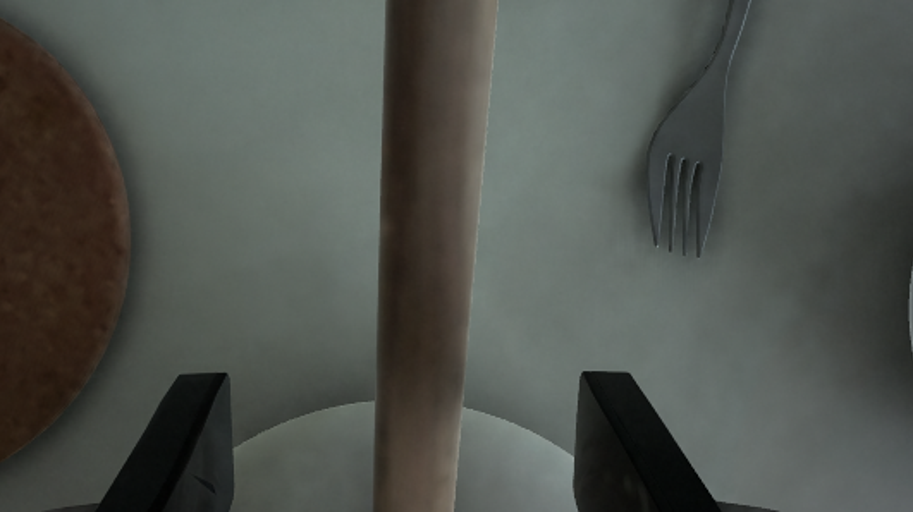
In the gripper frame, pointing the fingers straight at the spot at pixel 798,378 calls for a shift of 15 centimetres right and 8 centimetres down.
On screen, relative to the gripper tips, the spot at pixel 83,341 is higher.
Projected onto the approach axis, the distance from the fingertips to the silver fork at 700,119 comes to 17 centimetres.
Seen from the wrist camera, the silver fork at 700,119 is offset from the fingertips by 11 centimetres right.
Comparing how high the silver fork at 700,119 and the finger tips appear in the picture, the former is higher.
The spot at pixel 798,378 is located 22 centimetres from the end effector's fingertips.
